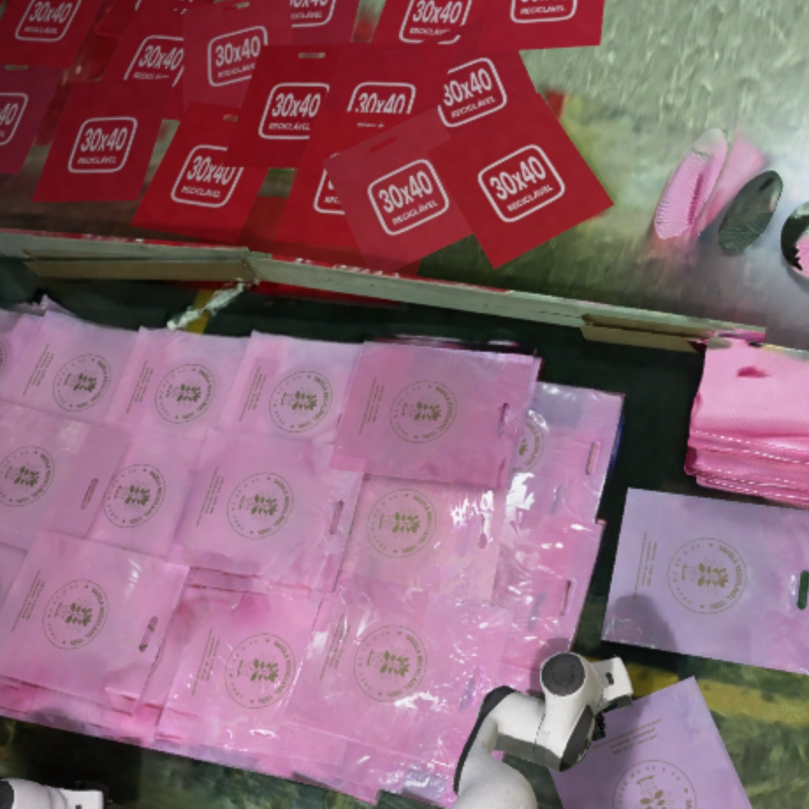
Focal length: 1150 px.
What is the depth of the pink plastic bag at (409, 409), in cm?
270.5
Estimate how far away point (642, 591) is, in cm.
229.6
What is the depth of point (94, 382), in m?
2.806
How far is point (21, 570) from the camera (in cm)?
260.8
